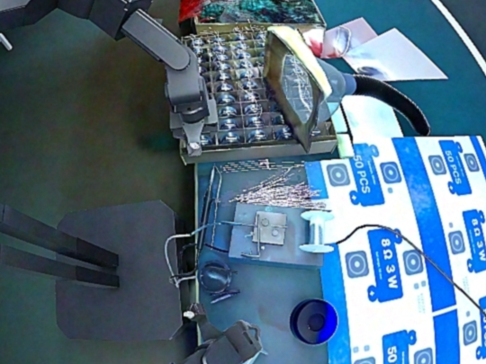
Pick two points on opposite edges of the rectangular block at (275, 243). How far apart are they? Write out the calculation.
Real size ≈ 13.2 cm
Endpoints: (274, 266), (279, 205)
Apparent size = √((279 − 274)² + (266 − 205)²) = 61 px
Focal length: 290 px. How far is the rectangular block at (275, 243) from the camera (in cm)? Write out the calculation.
Depth = focal length × real size ÷ apparent size = 290 × 13.2 ÷ 61 = 62.8 cm
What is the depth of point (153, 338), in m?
1.078
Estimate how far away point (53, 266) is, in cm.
73.4
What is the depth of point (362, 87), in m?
0.614
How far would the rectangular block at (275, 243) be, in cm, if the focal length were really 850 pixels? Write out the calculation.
Depth = focal length × real size ÷ apparent size = 850 × 13.2 ÷ 61 = 183.9 cm
